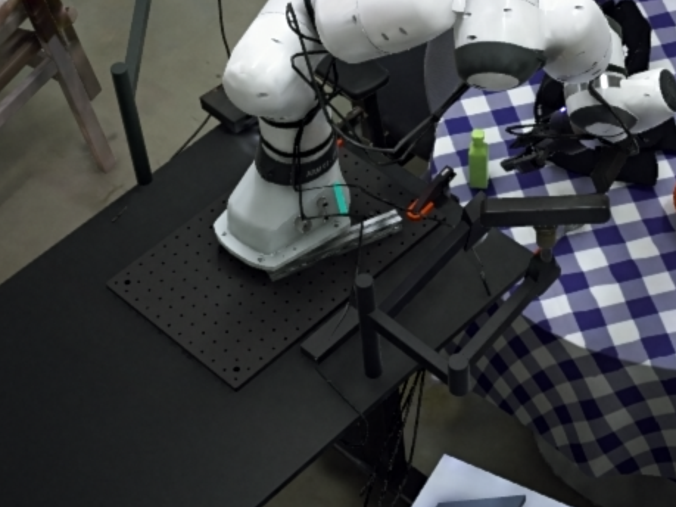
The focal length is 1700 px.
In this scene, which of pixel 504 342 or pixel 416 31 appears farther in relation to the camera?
pixel 504 342

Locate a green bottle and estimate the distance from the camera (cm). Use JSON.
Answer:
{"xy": [479, 152], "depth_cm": 287.0}

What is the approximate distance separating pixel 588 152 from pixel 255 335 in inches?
28.88

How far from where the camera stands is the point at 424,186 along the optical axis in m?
2.756

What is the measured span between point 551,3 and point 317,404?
0.674m

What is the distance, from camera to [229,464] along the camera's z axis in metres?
2.429

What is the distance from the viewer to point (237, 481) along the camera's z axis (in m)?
2.409

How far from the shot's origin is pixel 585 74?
235.8 cm

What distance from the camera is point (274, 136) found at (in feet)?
8.233

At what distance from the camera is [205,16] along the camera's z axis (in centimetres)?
443.8

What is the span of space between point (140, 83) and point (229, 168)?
1537 mm

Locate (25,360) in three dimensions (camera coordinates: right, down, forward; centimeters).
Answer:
(-47.3, 16.2, 258.0)

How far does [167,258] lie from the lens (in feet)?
8.796

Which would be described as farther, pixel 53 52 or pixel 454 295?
pixel 53 52

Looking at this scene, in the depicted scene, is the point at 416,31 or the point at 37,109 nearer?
the point at 416,31

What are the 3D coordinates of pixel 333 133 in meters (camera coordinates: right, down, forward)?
(-0.007, -0.181, 2.558)

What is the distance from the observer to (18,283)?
8.797ft

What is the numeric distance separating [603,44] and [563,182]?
0.629 metres
